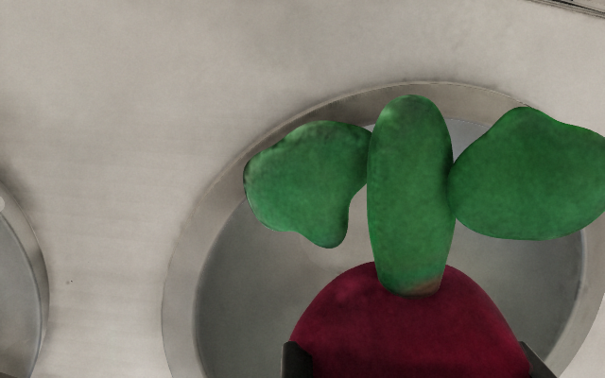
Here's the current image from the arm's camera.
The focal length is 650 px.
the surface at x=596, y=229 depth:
0.233 m
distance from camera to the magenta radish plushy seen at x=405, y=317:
0.143 m
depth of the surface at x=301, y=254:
0.288 m
